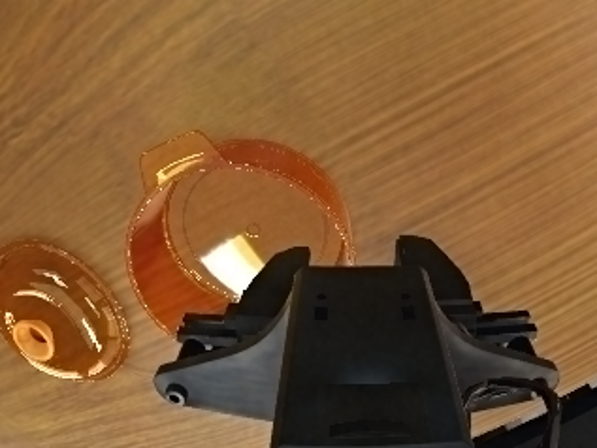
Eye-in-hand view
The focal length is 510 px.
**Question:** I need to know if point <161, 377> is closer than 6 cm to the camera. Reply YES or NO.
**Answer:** NO

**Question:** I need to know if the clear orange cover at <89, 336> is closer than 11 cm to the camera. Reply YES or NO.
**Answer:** NO

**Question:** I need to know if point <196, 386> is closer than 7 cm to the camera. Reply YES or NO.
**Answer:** NO

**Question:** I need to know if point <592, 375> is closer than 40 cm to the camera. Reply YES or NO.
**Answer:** YES

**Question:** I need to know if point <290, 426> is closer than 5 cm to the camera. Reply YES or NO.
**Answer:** NO

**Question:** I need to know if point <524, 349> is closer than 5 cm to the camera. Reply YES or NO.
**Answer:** NO

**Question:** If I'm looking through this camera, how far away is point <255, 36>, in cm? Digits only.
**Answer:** 18.1

